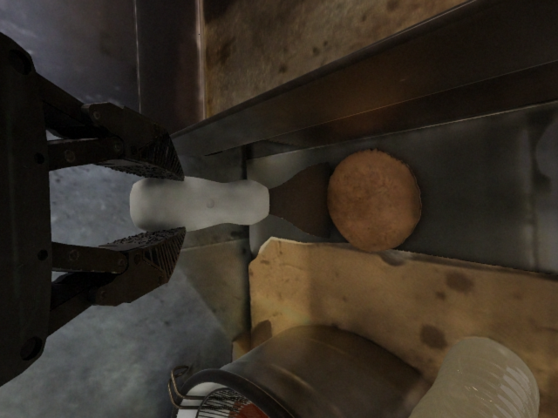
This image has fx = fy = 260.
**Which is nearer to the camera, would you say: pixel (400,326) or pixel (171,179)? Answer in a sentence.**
The closer one is pixel (171,179).

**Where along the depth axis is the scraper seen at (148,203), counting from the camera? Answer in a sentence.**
It's 16.8 centimeters away.

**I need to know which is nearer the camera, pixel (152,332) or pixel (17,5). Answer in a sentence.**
Pixel (17,5) is closest.

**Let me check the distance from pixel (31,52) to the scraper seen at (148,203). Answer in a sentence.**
That's roughly 28.3 centimeters.

